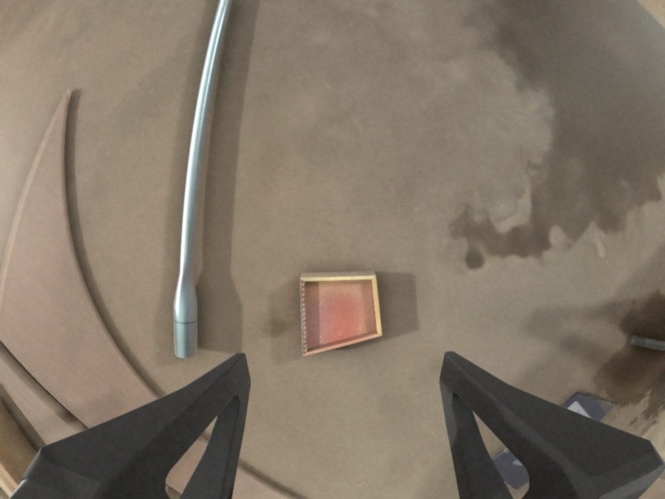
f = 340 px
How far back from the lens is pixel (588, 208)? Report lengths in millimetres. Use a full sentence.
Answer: From the viewpoint of this photo, pixel (588, 208) is 172 millimetres away.
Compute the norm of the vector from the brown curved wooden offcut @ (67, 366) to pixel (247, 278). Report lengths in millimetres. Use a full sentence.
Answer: The real-world distance between the brown curved wooden offcut @ (67, 366) and pixel (247, 278) is approximately 163 millimetres.
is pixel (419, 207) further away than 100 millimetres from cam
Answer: Yes
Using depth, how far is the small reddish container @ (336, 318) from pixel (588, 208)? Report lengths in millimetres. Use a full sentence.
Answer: The straight-line distance between the small reddish container @ (336, 318) and pixel (588, 208) is 168 millimetres.
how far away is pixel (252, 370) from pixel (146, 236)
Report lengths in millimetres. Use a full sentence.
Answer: A straight line from pixel (146, 236) to pixel (252, 370) would be 100 millimetres long.
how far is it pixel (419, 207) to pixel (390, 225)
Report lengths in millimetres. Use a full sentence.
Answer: The distance separating pixel (419, 207) and pixel (390, 225) is roughly 18 millimetres.
